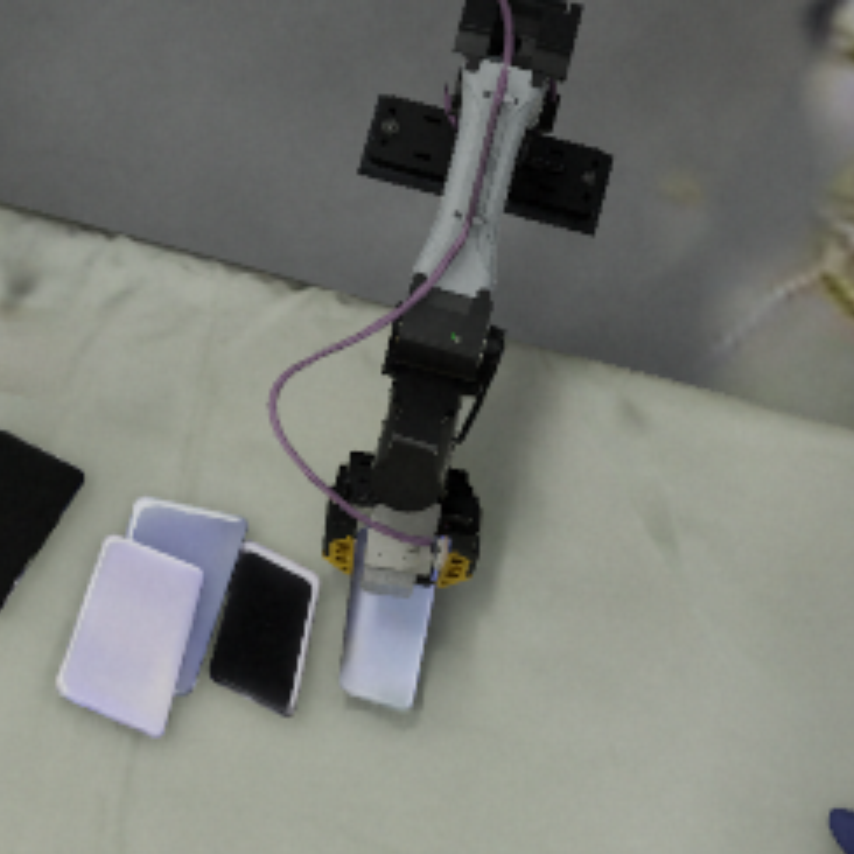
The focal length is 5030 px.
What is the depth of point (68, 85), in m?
4.876
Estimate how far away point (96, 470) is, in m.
4.142
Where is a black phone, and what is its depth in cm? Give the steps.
Location: (260, 593)
Endpoints: (224, 617), (311, 639)
Span in pixels = sqrt((311 - 224)^2 + (639 - 617)^2) = 90 px
Real span: about 7.3 cm
Depth = focal length * real span / span in pixels = 5030 * 7.3 / 90 = 408.0 cm
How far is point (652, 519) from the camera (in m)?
4.190
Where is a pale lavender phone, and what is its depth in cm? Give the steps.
Location: (138, 673)
Endpoints: (77, 617), (184, 653)
Span in pixels = sqrt((184 - 77)^2 + (653 - 617)^2) = 113 px
Real span: about 9.1 cm
Depth = focal length * real span / span in pixels = 5030 * 9.1 / 113 = 405.1 cm
